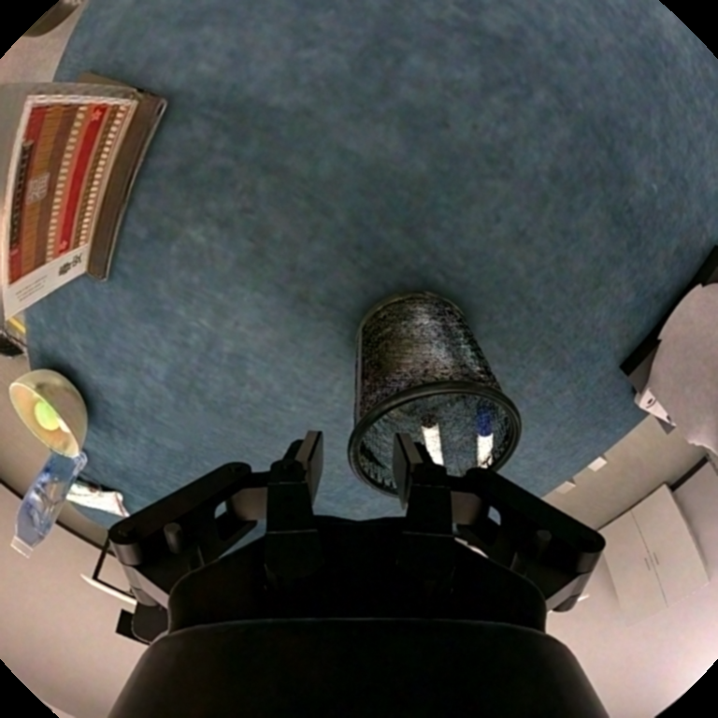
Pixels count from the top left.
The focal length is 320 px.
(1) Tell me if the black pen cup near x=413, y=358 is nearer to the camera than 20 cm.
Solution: yes
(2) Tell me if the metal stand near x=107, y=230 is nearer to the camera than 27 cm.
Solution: yes
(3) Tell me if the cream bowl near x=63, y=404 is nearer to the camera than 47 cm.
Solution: yes
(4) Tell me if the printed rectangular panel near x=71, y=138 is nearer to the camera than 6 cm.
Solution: no
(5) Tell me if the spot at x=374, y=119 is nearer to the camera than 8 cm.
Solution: no
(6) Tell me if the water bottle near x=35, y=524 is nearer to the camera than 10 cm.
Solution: no
